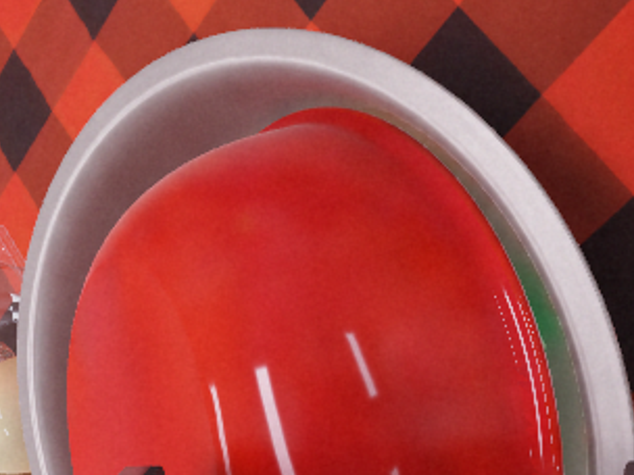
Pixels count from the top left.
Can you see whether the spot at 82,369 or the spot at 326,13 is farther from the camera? the spot at 326,13
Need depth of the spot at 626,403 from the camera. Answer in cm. roughly 15.8cm
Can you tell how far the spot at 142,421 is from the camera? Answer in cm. roughly 19.0cm
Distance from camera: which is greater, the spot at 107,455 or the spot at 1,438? the spot at 1,438
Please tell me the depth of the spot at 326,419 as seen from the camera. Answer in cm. roughly 15.4cm
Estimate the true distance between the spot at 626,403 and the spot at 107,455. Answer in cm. roughly 12.4cm
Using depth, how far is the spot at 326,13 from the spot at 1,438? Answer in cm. roughly 19.1cm
